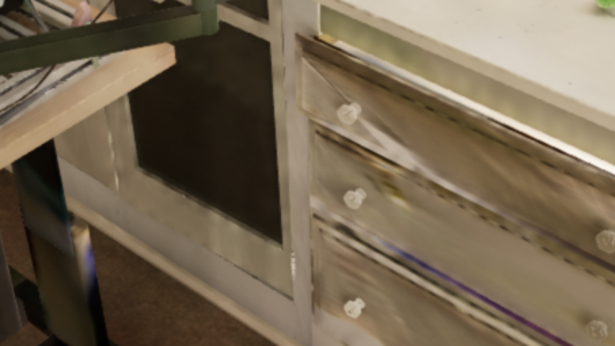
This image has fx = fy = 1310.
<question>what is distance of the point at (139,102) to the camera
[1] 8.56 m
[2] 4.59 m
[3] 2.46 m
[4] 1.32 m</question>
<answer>3</answer>
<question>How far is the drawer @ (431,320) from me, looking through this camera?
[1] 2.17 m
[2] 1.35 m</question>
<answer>1</answer>
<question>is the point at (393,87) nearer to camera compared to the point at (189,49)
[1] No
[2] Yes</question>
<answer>2</answer>
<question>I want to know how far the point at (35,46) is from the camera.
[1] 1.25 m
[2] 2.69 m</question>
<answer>1</answer>
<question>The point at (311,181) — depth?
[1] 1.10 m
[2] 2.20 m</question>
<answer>2</answer>
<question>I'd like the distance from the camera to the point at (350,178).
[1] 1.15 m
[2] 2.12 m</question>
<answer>2</answer>
